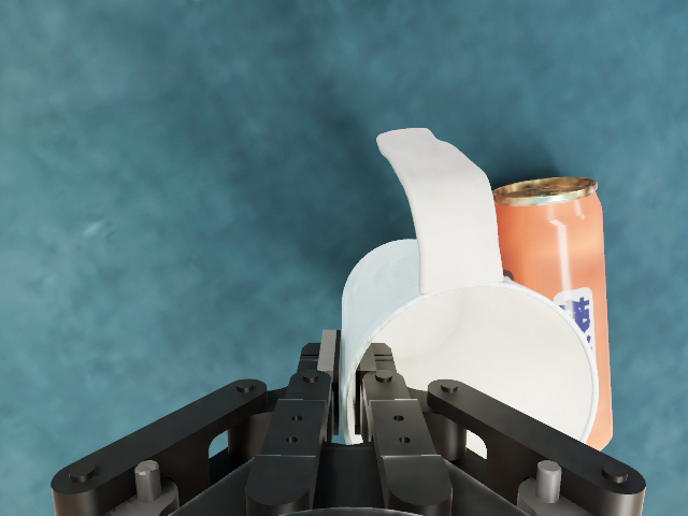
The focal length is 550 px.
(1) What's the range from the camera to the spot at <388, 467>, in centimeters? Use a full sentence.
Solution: Seen from the camera, the spot at <388, 467> lies at a depth of 10.6 cm.
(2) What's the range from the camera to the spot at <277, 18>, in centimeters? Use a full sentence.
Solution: Seen from the camera, the spot at <277, 18> lies at a depth of 27.6 cm.
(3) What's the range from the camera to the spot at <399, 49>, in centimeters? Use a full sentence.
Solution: Seen from the camera, the spot at <399, 49> lies at a depth of 28.5 cm.
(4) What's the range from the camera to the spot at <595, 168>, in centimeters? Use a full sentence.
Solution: Seen from the camera, the spot at <595, 168> lies at a depth of 30.9 cm.
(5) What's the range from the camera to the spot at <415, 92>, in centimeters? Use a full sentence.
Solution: Seen from the camera, the spot at <415, 92> lies at a depth of 29.1 cm.
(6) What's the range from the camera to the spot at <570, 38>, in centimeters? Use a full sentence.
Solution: Seen from the camera, the spot at <570, 38> lies at a depth of 29.1 cm.
